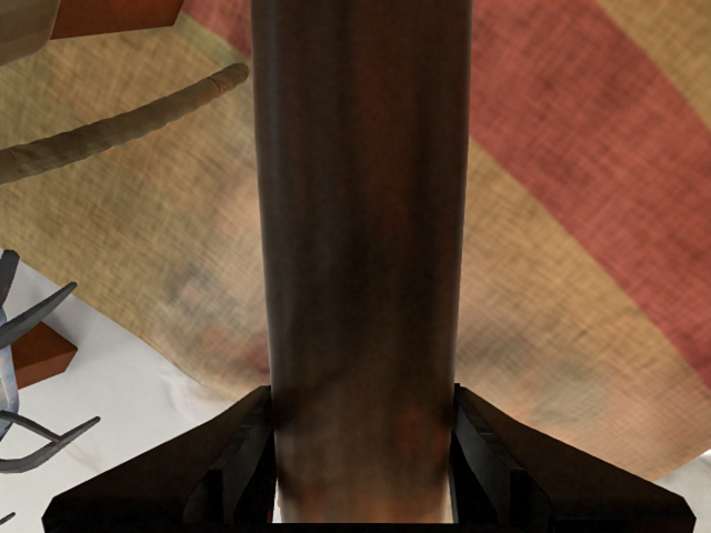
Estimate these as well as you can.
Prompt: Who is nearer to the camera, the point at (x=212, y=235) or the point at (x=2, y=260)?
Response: The point at (x=2, y=260).

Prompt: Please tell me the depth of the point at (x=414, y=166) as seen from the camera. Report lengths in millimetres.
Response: 119 millimeters.

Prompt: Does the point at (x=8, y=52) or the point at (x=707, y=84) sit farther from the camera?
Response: The point at (x=707, y=84).

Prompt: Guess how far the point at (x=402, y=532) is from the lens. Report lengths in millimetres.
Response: 97 millimeters.

